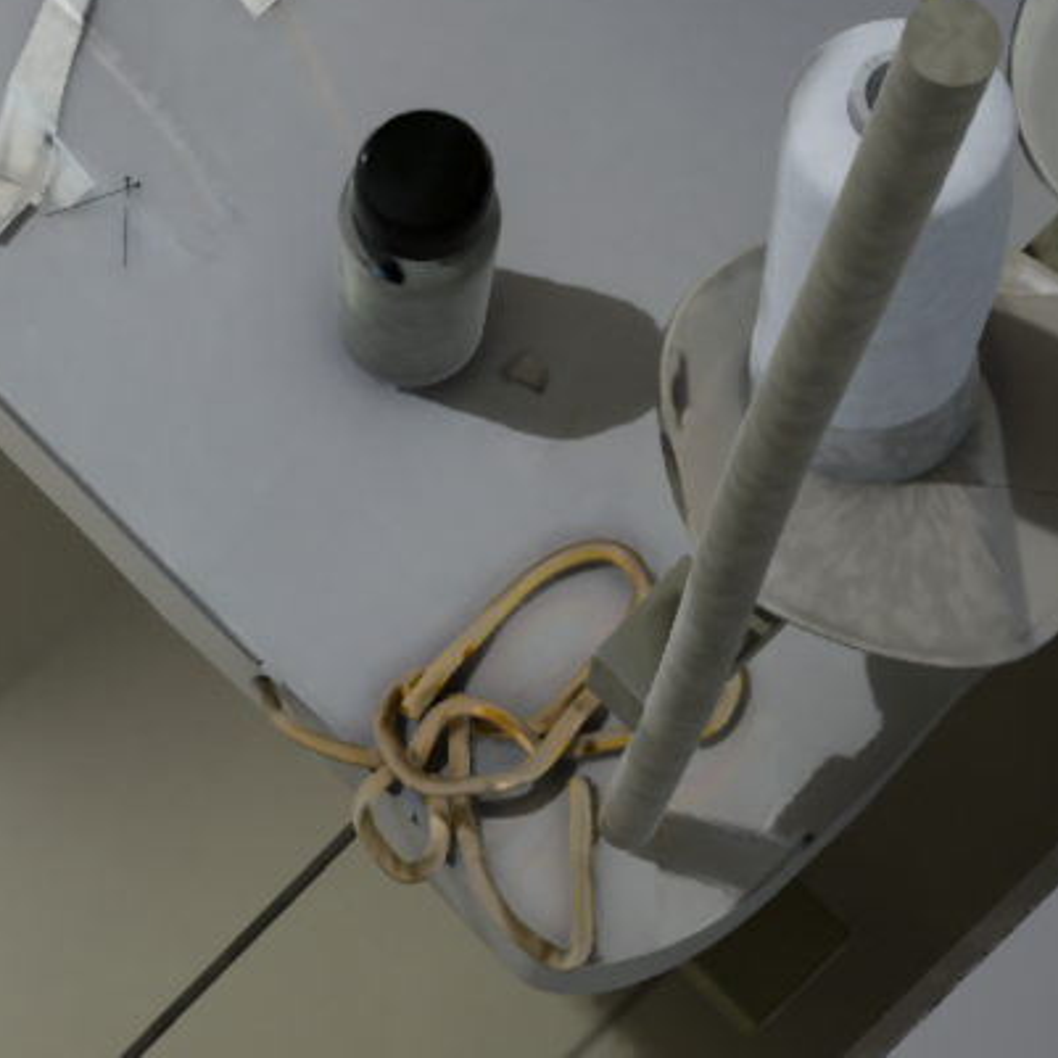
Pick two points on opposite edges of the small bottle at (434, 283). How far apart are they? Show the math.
Physical size ≈ 4.4 cm
Edges: (335, 273), (490, 290)
Size in the image = √((490 − 335)² + (290 − 273)²) = 156 px
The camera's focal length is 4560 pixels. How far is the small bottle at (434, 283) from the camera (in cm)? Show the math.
Depth = focal length × physical size / size in the image = 4560 × 4.4 / 156 = 128.6 cm
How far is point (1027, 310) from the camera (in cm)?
121.6
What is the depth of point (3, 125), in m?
1.373
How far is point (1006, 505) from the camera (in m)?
1.193
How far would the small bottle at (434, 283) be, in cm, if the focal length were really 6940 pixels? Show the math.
Depth = focal length × physical size / size in the image = 6940 × 4.4 / 156 = 195.7 cm
